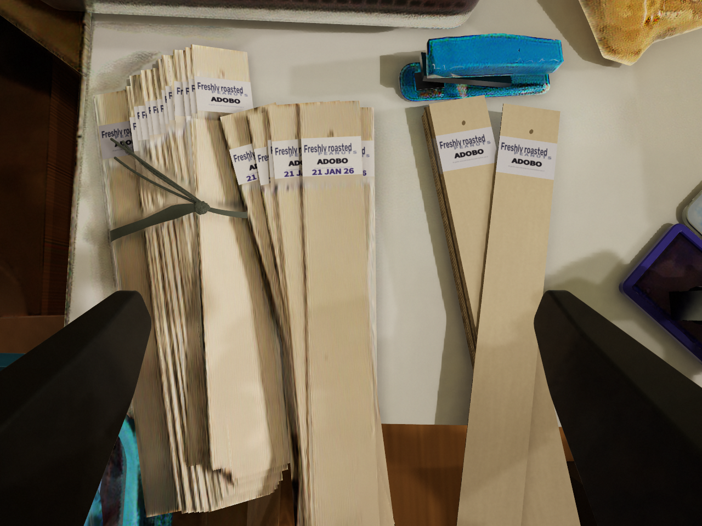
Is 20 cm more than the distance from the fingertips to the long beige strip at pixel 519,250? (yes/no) no
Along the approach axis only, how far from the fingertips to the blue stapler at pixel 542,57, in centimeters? 30.0 cm
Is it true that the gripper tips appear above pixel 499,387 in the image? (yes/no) yes
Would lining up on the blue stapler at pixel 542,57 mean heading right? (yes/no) yes
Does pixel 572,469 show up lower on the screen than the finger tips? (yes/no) yes
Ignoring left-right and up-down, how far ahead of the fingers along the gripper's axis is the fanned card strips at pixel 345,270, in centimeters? 18.0 cm
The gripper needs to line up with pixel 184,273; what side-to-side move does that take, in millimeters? left by 128 mm
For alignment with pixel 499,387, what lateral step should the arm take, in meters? right by 0.111 m
